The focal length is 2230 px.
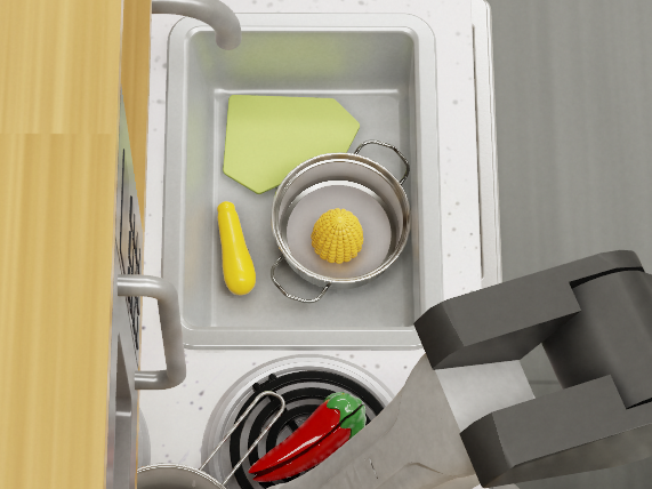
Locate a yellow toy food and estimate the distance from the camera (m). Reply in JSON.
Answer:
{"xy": [246, 279], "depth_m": 1.539}

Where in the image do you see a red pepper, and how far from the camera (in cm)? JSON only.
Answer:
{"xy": [341, 406], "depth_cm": 141.2}

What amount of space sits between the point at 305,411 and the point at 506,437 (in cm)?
40.1

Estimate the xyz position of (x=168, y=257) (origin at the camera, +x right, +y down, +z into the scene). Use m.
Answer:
(-0.106, 0.009, 1.500)

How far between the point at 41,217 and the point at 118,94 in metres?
0.07

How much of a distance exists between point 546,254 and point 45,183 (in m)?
1.17

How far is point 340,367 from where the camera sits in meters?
1.47

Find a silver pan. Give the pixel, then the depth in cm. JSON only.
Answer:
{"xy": [310, 187], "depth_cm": 158.2}

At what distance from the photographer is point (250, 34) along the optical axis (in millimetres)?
1573

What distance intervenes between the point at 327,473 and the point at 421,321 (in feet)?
0.39

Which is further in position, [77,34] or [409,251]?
[409,251]

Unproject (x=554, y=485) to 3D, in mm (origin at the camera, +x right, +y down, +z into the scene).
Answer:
(207, 218, 2031)

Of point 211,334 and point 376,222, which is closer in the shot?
point 211,334

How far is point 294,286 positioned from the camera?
156.0 cm

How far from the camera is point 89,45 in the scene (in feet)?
3.37

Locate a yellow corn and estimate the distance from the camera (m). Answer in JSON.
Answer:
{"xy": [337, 247], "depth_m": 1.543}

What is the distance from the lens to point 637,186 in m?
2.15

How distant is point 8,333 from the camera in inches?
38.19

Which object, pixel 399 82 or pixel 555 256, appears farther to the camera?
pixel 555 256

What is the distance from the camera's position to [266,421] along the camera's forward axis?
4.735ft

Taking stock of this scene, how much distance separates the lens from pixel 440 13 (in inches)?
62.28
